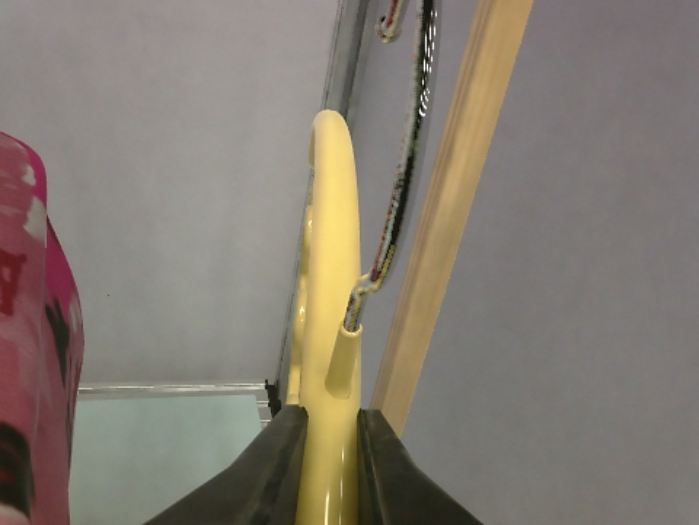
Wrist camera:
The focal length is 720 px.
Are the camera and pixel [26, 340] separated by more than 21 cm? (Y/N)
Y.

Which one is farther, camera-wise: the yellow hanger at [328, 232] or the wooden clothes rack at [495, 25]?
wooden clothes rack

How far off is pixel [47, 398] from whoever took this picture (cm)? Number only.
34.2

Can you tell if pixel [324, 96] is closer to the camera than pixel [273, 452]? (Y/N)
N.

